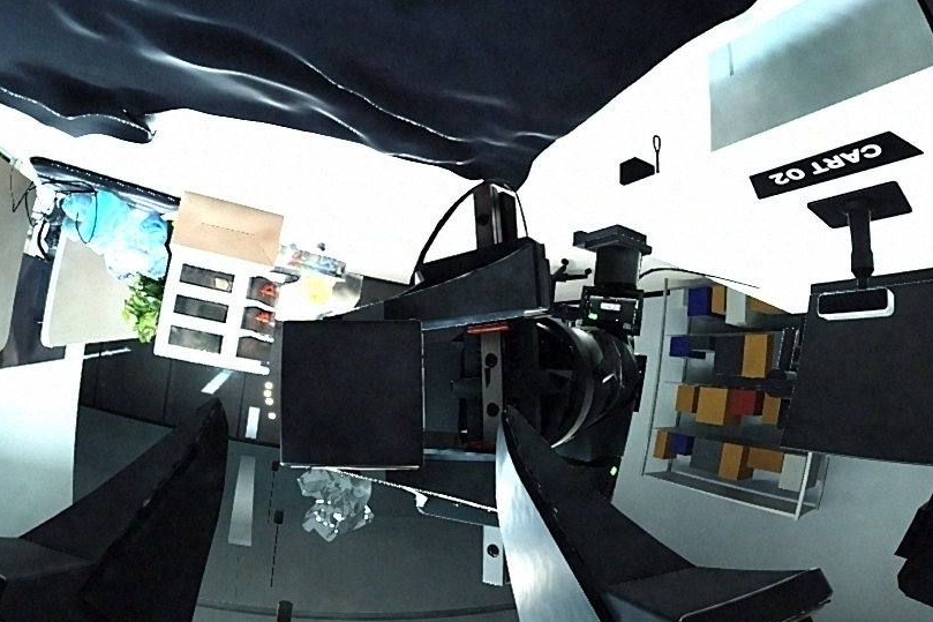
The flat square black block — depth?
From the viewpoint of this photo, the flat square black block is 11.4 centimetres away.
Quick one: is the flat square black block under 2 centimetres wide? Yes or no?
no
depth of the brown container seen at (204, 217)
The distance between the lens and the brown container seen at (204, 217) is 67.0 centimetres.
